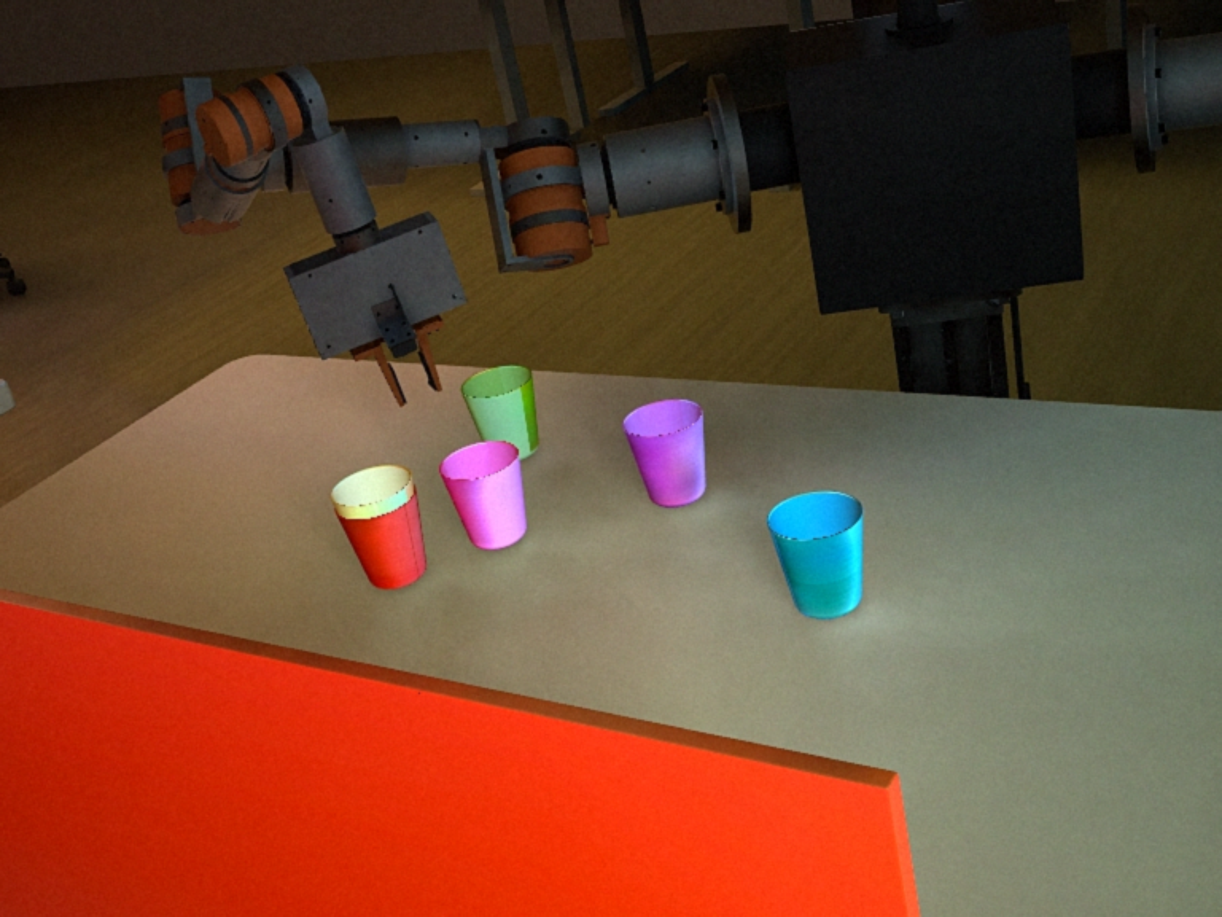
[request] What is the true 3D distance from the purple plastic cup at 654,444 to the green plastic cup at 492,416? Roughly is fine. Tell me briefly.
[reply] 0.2 metres or so.
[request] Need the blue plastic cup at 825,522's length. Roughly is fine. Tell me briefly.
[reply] Roughly 0.1 metres.
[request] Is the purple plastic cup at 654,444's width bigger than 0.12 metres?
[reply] No.
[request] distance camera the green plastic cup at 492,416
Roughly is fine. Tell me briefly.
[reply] It's about 1.5 metres away.
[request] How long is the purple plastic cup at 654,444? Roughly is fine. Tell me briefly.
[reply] 0.1 metres, roughly.
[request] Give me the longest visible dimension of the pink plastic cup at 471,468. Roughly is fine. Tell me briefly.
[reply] My estimate is 0.1 metres.
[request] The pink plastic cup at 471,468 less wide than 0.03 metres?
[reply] No.
